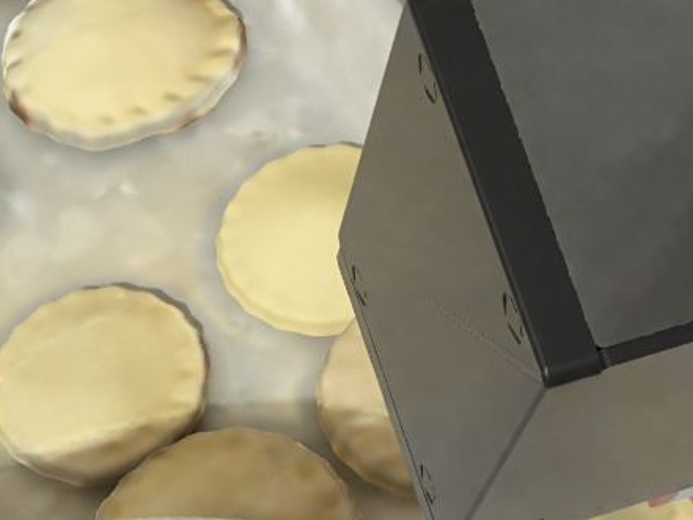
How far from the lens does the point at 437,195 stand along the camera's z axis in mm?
320

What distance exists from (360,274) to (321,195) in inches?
11.27

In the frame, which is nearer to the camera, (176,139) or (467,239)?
(467,239)

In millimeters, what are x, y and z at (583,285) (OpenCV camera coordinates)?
(24, 2, 300)

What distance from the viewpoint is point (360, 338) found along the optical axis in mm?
644

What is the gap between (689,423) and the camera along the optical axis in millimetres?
341

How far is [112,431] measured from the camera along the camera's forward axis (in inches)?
25.01

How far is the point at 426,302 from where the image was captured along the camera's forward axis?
34.2 cm

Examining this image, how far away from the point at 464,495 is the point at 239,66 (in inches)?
14.18

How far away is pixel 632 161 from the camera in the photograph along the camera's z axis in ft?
1.000

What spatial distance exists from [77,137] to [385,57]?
0.074 metres

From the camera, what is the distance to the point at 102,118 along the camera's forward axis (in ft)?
2.268

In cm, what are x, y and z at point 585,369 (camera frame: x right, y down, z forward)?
(2.4, 1.1, 29.8)

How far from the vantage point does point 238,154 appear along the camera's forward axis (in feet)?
2.256

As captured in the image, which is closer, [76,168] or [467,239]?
[467,239]

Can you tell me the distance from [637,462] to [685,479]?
2.5cm

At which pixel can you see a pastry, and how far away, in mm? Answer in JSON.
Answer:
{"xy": [143, 54], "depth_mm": 696}

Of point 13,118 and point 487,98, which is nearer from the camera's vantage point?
point 487,98
